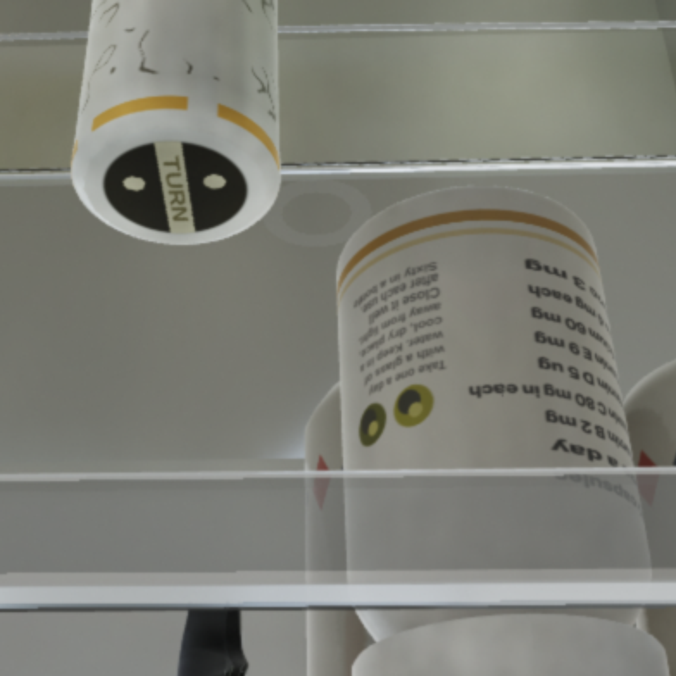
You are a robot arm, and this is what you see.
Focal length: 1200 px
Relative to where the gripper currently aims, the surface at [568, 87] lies 63 mm right and 80 mm up.
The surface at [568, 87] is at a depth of 352 mm.
